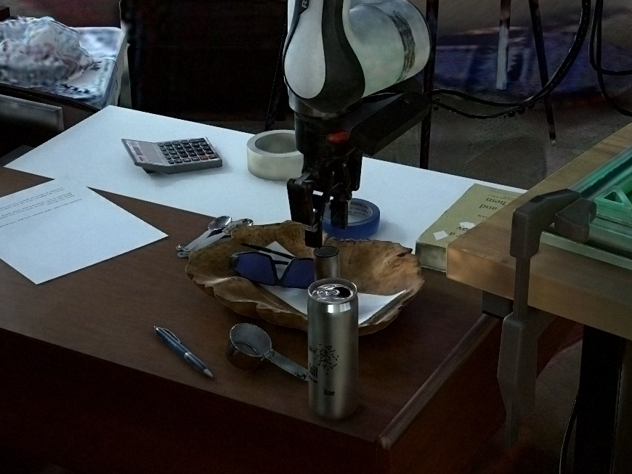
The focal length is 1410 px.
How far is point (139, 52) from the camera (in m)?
3.379
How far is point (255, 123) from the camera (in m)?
3.443
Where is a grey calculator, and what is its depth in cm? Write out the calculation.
Location: (169, 157)
Opposite edges: (130, 157), (218, 154)
Size in pixels = √((218 - 130)² + (157 - 154)²) = 88 px
Real size ≈ 14.2 cm
Depth = focal length × real size / size in pixels = 1410 × 14.2 / 88 = 227.5 cm
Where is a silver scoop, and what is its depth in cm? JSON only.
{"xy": [253, 345], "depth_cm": 172.7}
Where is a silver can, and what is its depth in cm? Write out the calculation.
Location: (327, 394)
Opposite edges: (333, 278), (333, 420)
Size in pixels = 420 - 278 = 142 px
Real size ≈ 16.2 cm
Depth = focal length × real size / size in pixels = 1410 × 16.2 / 142 = 160.9 cm
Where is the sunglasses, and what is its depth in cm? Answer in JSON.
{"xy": [298, 271], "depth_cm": 183.8}
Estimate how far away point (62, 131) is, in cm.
254.8
